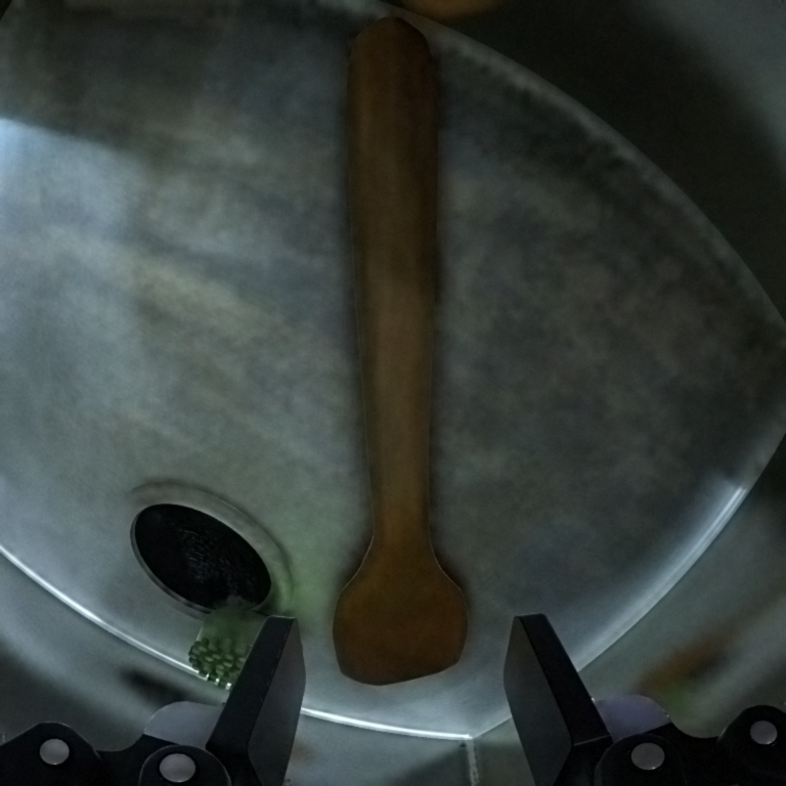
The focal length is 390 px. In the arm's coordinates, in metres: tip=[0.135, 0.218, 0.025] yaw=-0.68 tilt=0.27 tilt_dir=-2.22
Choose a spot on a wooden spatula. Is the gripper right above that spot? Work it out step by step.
Wooden spatula: at (396, 103)
Spot straight below the gripper: (399, 479)
Offset right in the picture ~ -0.001 m
Offset up in the picture ~ 0.132 m
Picture right, in the arm's axes = (cos(yaw), sin(yaw)) = (cos(-0.68), sin(-0.68)) = (0.778, -0.629)
Picture up, in the arm's axes = (-sin(yaw), cos(yaw)) = (0.629, 0.778)
Move = offset right * picture right + offset up * picture up = -0.001 * (0.778, -0.629) + 0.132 * (0.629, 0.778) = (0.082, 0.103) m
New position = tip + move = (0.135, 0.218) + (0.082, 0.103) = (0.217, 0.321) m
Distance to move = sqrt(0.082**2 + 0.103**2) = 0.132 m
Lined up (within 0.02 m)? 0.132 >= 0.02, so no
